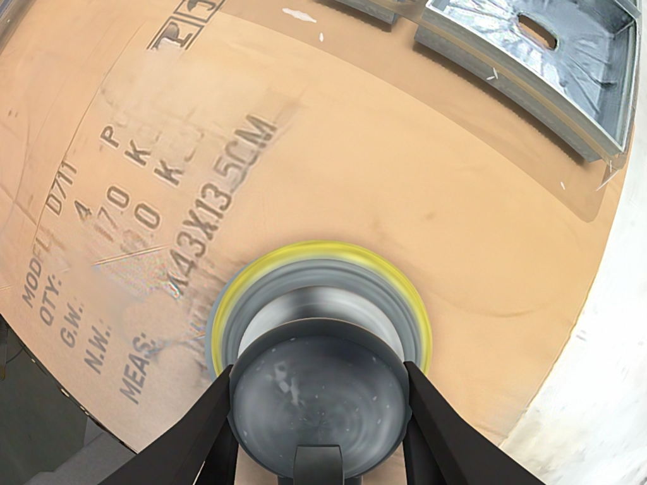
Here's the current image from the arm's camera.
gripper advance to level with the box seen at <601, 90> ... 11 cm
offset from gripper axis to the box seen at <601, 90> ... 19 cm right and 11 cm up
